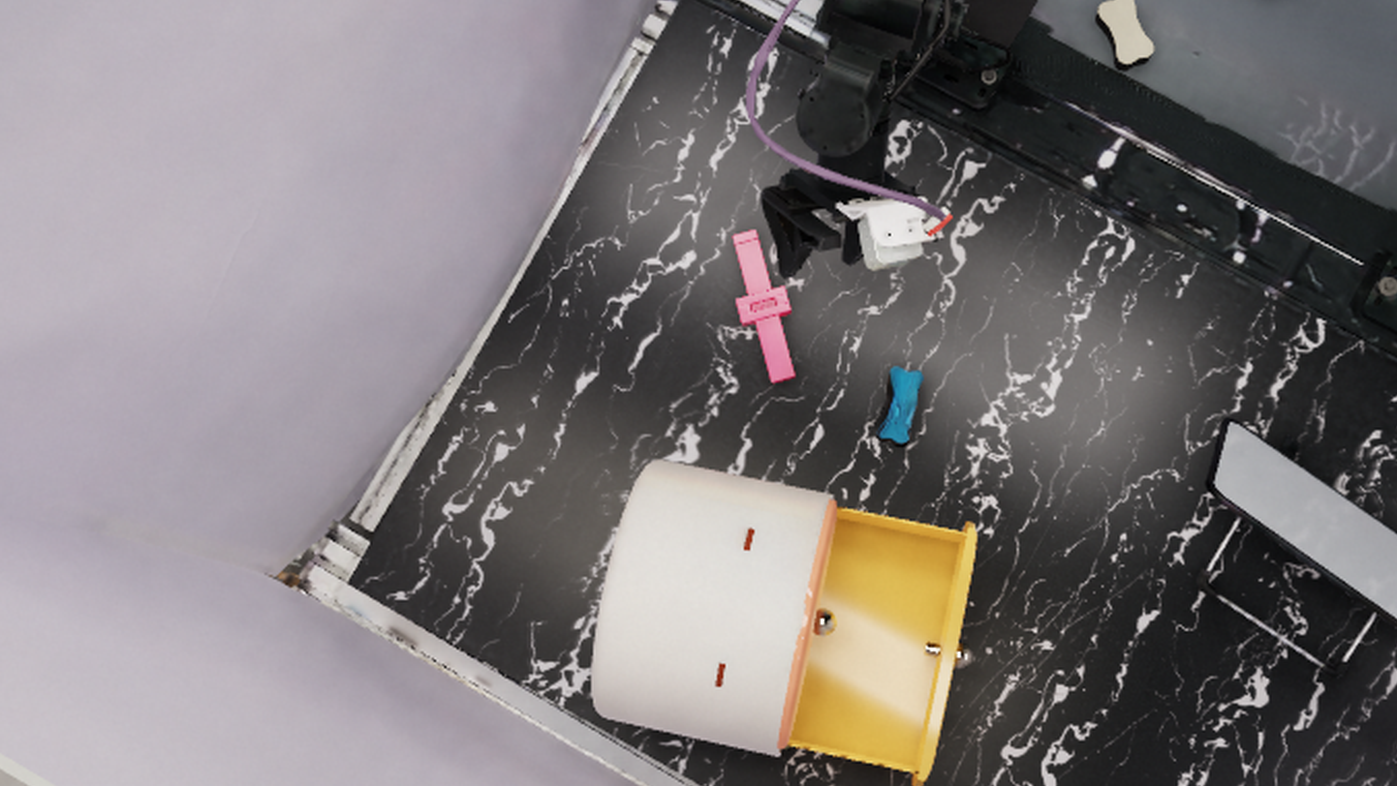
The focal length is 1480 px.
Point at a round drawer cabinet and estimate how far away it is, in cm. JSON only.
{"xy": [771, 642], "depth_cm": 122.2}
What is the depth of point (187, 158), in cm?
90.7
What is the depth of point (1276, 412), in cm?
146.1
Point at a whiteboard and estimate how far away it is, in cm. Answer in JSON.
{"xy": [1348, 542], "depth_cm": 132.7}
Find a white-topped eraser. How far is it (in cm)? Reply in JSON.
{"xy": [1119, 9], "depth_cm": 150.0}
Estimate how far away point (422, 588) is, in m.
1.507
